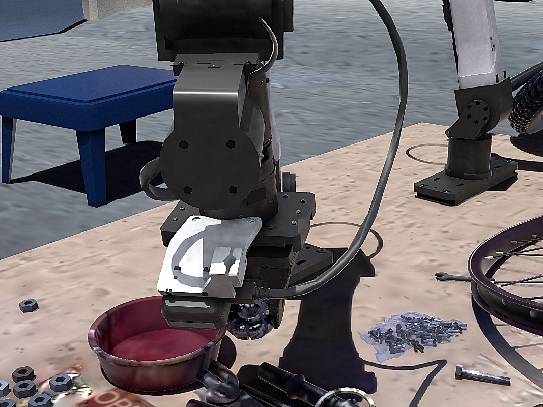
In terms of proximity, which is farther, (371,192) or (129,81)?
(129,81)

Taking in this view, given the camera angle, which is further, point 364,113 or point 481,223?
point 364,113

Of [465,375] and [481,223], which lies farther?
[481,223]

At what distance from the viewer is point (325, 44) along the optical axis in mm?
2330

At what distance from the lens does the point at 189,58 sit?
45.3cm

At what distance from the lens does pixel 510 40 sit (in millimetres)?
2095

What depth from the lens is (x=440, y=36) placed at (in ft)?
7.277

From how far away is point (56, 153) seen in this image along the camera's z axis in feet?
4.601

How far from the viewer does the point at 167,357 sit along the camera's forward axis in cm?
68.5

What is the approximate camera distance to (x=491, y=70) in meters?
1.029

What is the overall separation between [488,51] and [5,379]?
0.745m

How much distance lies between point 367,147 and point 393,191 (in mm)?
237

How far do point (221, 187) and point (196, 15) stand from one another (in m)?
0.109

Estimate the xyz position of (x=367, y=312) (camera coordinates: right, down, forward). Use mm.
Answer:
(99, 112, 764)

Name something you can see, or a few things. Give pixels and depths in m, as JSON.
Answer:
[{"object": "blue stool", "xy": [114, 90], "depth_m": 1.152}, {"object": "bicycle wheel", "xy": [531, 321], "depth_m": 0.617}, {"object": "dark collared cylinder", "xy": [304, 389], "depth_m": 0.608}]

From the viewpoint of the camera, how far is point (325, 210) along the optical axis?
1.042 meters

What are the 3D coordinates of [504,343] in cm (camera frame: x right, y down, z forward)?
(21.9, 13.2, 70.0)

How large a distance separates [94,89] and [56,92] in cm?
5.7
